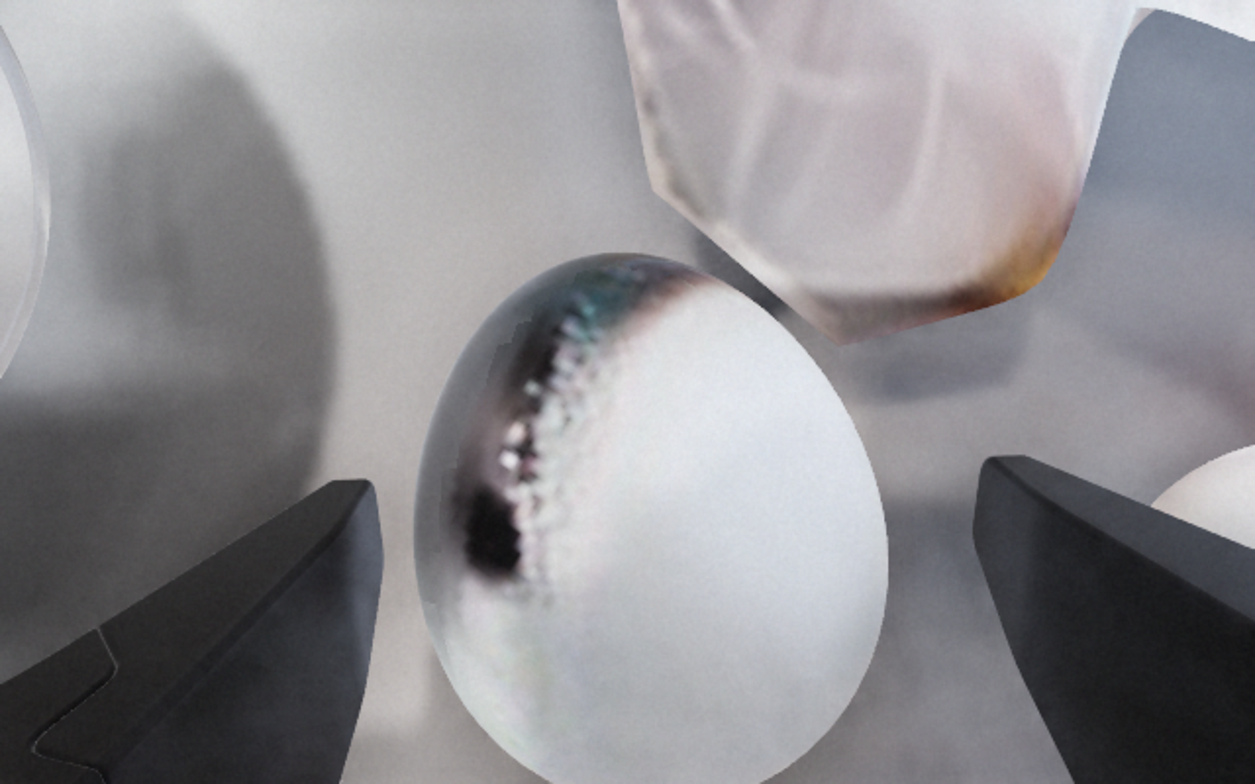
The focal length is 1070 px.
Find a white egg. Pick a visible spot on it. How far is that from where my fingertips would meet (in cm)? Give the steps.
Where the fingertips would meet: pixel (680, 514), depth ≈ 11.1 cm
White egg: pixel (636, 541), depth ≈ 8.8 cm
Forward = object depth − fingertip depth = 8.8 − 11.1 = -2.3 cm
Right of the fingertips ≈ -0.5 cm
Down from the fingertips ≈ 0.0 cm
Straight-line distance = √(forward² + right² + down²) = √((-2.3)² + (-0.5)² + 0.0²) = 2.4 cm
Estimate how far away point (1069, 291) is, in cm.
14.2
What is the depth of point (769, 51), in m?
0.104
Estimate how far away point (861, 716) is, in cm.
13.9
